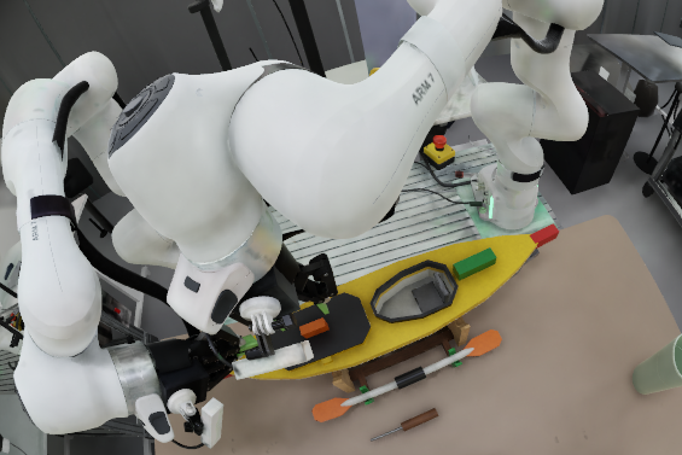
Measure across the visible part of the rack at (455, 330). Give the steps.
Physical size ≈ 24.0 cm
Opposite edges: (337, 387), (469, 330)
Size in pixels = √((469 - 337)² + (387 - 330)²) = 144 px
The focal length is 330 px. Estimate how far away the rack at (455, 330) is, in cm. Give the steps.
Depth = focal length × physical size / size in pixels = 330 × 24.0 / 144 = 55.0 cm
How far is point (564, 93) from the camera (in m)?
0.49
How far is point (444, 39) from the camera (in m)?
0.18
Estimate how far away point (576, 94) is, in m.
0.51
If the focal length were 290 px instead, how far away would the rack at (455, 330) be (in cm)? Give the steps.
Depth = focal length × physical size / size in pixels = 290 × 24.0 / 144 = 48.3 cm
